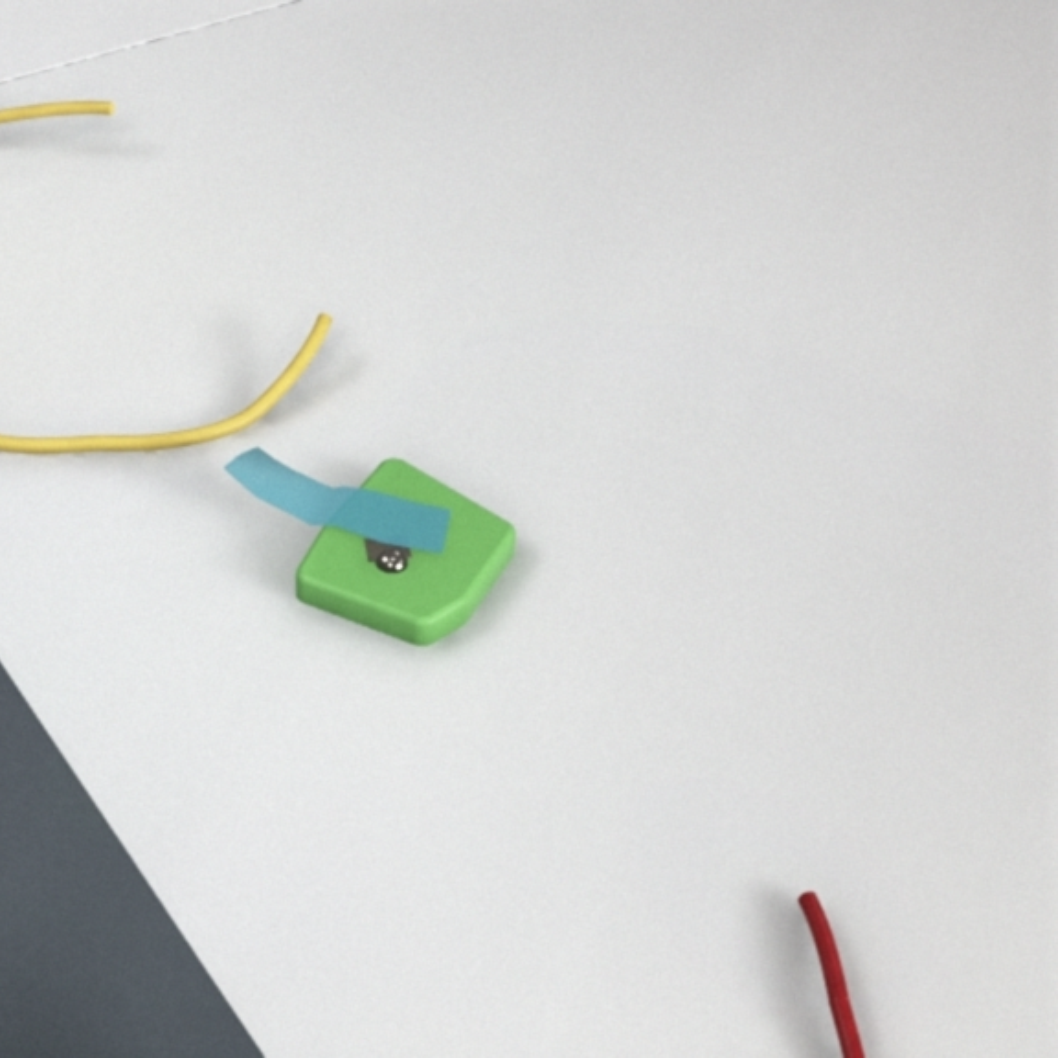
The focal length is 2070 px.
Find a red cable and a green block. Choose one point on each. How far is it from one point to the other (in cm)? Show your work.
Red cable: at (820, 930), depth: about 38.3 cm
Green block: at (434, 561), depth: about 46.0 cm
Difference across the image: about 9.6 cm
Depth difference = 46.0 - 38.3 = 7.7 cm
Straight-line distance = sqrt(difference across the image^2 + depth difference^2) = sqrt(9.6^2 + 7.7^2) = 12.3 cm
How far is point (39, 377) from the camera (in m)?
0.527
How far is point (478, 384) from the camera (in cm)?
52.7
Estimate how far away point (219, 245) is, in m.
0.579
